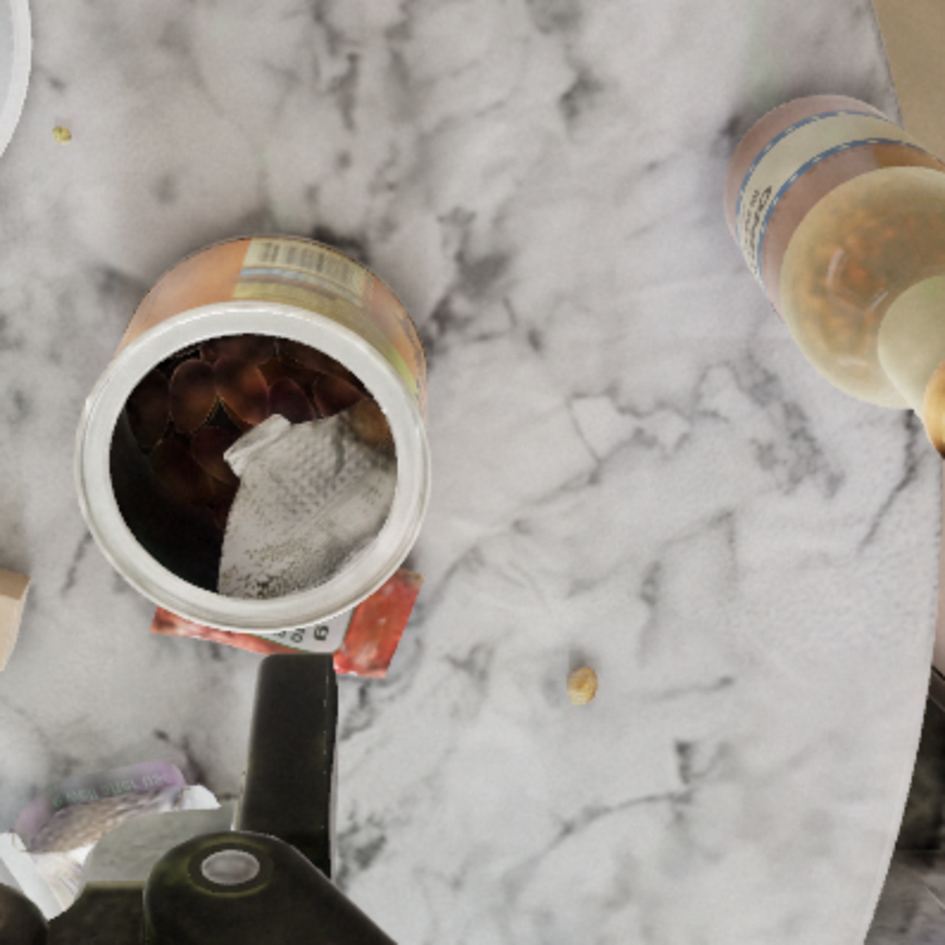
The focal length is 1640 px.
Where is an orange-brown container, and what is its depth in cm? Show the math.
Location: (248, 353)
Edges: (252, 236), (252, 632)
Size in the image = 632 - 236 = 396 px
Real size ≈ 10.1 cm
Depth = focal length * real size / size in the image = 1640 * 10.1 / 396 = 41.8 cm
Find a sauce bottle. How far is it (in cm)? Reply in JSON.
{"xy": [855, 220], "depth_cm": 32.5}
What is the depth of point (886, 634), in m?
0.47
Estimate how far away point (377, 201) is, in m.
0.43
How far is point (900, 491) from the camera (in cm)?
45.5
